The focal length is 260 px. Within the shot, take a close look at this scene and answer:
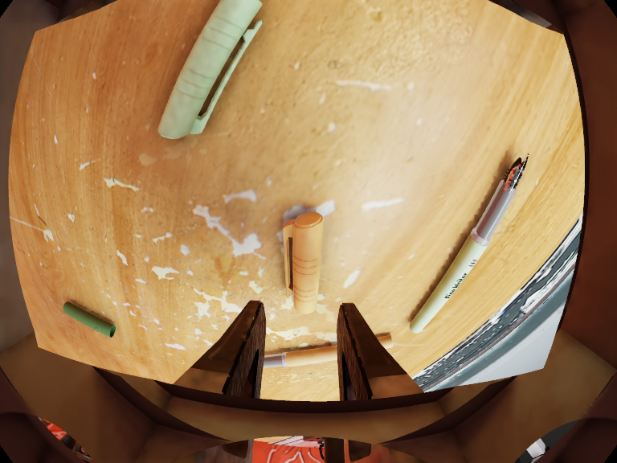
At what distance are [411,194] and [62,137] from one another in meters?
0.178

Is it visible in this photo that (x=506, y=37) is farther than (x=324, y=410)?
Yes

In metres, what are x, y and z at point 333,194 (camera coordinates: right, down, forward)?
(0.011, -0.015, 0.108)

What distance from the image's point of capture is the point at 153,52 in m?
0.070

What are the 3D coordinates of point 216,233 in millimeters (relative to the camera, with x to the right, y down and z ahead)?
(-44, 1, 119)

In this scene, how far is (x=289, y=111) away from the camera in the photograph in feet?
0.287

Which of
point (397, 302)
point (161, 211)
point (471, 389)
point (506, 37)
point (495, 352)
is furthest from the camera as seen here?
point (495, 352)

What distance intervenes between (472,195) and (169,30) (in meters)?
0.148

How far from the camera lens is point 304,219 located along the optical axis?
4.18 inches

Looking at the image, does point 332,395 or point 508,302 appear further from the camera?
point 332,395

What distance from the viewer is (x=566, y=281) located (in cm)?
15.2

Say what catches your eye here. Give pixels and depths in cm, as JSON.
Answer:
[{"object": "orange pen cap", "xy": [304, 241], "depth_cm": 10.6}, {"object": "dark green pen cap", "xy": [104, 324], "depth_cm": 16.7}, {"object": "light green pen cap", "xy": [218, 37], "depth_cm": 6.1}]

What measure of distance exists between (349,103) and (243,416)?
0.311 ft

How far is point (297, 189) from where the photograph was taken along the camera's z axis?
0.106m

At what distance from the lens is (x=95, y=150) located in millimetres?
91

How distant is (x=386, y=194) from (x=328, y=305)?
7.7 centimetres

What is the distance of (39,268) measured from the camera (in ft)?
0.467

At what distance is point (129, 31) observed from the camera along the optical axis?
6.3 centimetres
